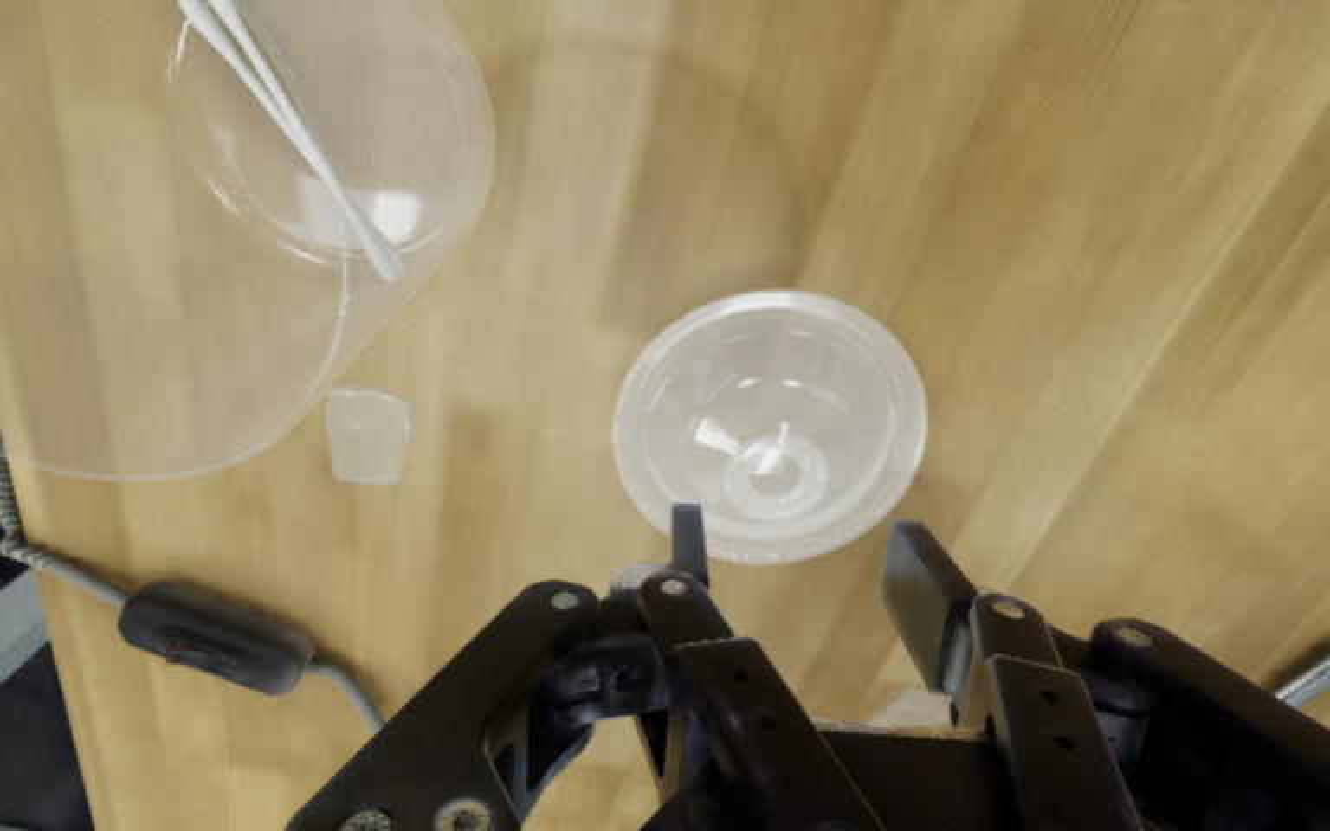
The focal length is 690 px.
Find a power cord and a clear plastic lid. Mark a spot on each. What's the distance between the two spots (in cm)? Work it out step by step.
Power cord: at (187, 634), depth ≈ 24.2 cm
Clear plastic lid: at (766, 411), depth ≈ 18.6 cm
Difference in the image plane ≈ 21.0 cm
Depth difference = 24.2 - 18.6 = 5.6 cm
Distance = √(difference in the image plane² + depth difference²) = √(21.0² + 5.6²) = 21.7 cm
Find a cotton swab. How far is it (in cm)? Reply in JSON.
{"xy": [201, 16], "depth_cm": 15.3}
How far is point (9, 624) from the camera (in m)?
0.930
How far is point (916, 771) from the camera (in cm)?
8.6
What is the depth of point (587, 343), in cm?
20.3
